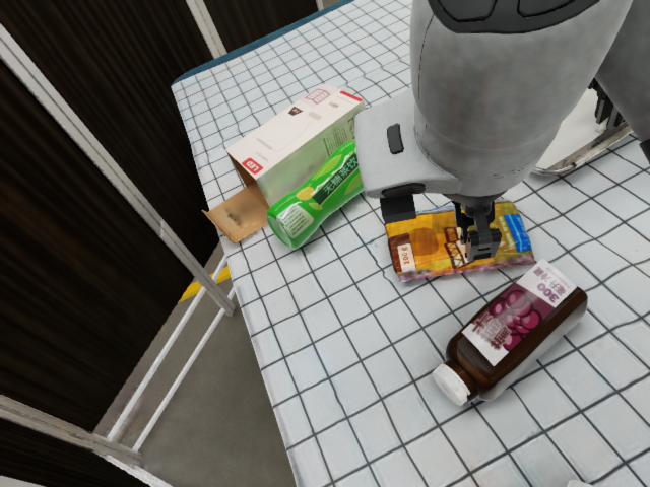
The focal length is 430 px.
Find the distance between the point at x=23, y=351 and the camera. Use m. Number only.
0.902

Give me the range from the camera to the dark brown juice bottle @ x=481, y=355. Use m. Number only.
0.395

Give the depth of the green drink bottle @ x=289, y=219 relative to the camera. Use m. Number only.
0.553

